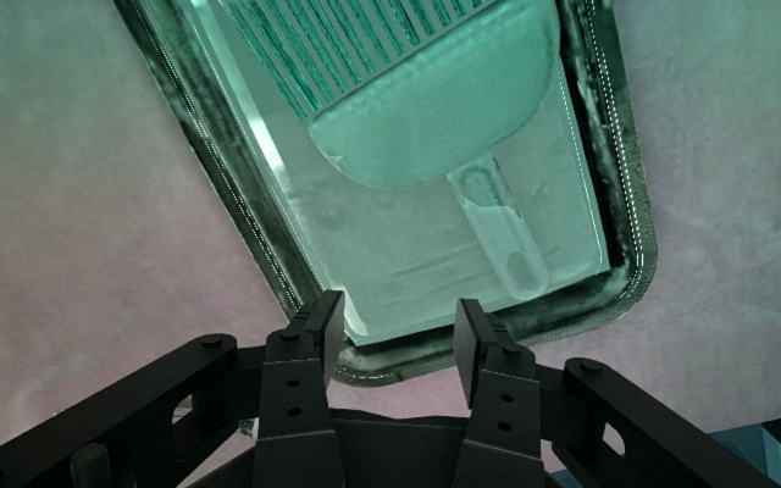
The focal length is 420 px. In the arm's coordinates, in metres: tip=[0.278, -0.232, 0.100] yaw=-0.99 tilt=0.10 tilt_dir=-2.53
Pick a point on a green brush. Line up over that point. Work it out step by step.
Green brush: at (444, 96)
Going straight down, the gripper lands at: (401, 258)
Offset right in the image ≈ 0.014 m
Offset up in the image ≈ 0.078 m
Image right, in the arm's axes = (cos(yaw), sin(yaw)) = (cos(-0.99), sin(-0.99)) = (0.549, -0.836)
Image up, in the arm's axes = (-sin(yaw), cos(yaw)) = (0.836, 0.549)
Move = offset right · image right + offset up · image up = 0.014 · (0.549, -0.836) + 0.078 · (0.836, 0.549) = (0.073, 0.031) m
Target = tip + move = (0.278, -0.232) + (0.073, 0.031) = (0.351, -0.201) m
Distance to move = √(0.073² + 0.031²) = 0.079 m
Already lined up (within 0.02 m)? 0.079 ≥ 0.02, so no
